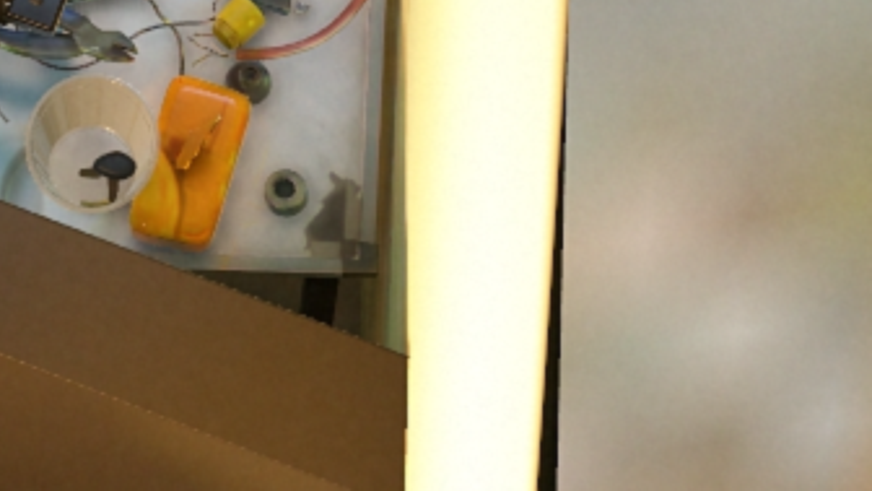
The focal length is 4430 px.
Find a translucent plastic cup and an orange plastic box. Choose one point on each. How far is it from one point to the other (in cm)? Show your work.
Translucent plastic cup: at (58, 144), depth ≈ 370.7 cm
Orange plastic box: at (214, 149), depth ≈ 366.1 cm
Difference in the image plane ≈ 12.8 cm
Depth difference = 370.7 - 366.1 = 4.6 cm
Straight-line distance = √(difference in the image plane² + depth difference²) = √(12.8² + 4.6²) = 13.6 cm
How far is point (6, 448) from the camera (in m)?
3.354
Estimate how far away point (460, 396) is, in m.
2.482
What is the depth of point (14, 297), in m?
3.217
